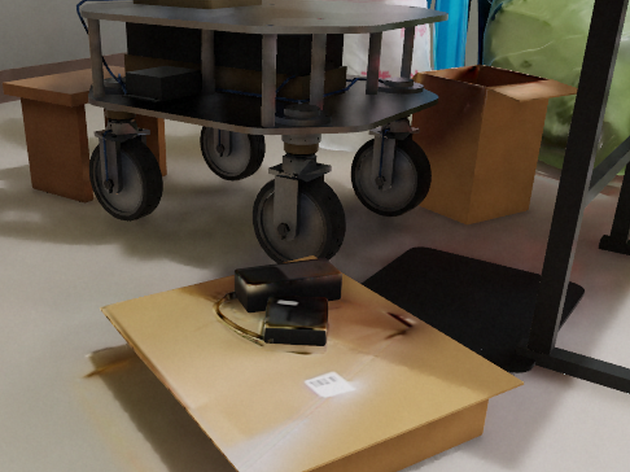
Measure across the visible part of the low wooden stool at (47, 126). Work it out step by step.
True size ~ 26.0 cm
Opposite edges: (47, 75), (48, 192)
Size in pixels = sqrt((48 - 47)**2 + (192 - 75)**2) = 117 px
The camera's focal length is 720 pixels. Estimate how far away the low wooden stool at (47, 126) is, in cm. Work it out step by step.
Depth = focal length * true size / size in pixels = 720 * 26.0 / 117 = 160.0 cm
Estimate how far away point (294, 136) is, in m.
1.111
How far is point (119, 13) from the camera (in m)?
1.162
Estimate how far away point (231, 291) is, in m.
0.992
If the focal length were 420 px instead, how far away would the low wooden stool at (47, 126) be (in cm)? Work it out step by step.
Depth = focal length * true size / size in pixels = 420 * 26.0 / 117 = 93.3 cm
